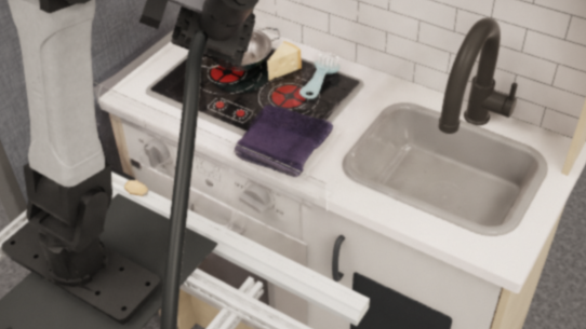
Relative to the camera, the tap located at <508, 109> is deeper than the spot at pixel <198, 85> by 0.464 m.
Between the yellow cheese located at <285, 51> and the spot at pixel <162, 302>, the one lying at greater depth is the yellow cheese located at <285, 51>.
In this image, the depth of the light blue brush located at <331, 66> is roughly 1.132 m.
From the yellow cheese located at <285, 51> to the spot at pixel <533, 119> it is 0.374 m.
